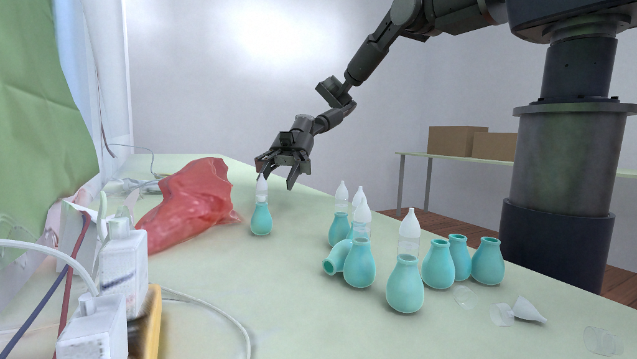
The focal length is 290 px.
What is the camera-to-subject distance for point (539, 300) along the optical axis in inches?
12.36

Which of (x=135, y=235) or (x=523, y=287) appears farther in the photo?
(x=523, y=287)

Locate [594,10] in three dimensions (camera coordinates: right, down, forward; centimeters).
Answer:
(45.8, -28.0, 48.3)

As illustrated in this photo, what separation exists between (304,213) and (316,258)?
230 mm

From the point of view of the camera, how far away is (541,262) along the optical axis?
1.800 feet

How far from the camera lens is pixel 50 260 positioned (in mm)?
369

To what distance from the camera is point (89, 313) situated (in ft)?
0.494

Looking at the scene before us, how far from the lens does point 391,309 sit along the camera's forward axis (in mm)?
289

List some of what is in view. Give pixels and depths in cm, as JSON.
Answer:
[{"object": "teal bulb", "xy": [258, 225], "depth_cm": 47.4}, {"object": "red bag", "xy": [180, 206], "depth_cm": 45.2}, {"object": "white charger", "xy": [122, 270], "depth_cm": 20.6}]

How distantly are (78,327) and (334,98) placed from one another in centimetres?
99.1

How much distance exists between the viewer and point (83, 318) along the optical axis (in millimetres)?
149

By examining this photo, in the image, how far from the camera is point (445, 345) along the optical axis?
0.241 m

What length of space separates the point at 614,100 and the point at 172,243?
76.6 cm

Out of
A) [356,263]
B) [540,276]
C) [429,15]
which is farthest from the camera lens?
[429,15]

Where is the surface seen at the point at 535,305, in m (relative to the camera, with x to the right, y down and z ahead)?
(0.227, 0.131, 0.305)

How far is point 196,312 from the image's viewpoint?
273 millimetres

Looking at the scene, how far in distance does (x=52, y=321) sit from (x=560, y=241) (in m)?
0.725

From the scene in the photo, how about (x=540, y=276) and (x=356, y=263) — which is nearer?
(x=356, y=263)
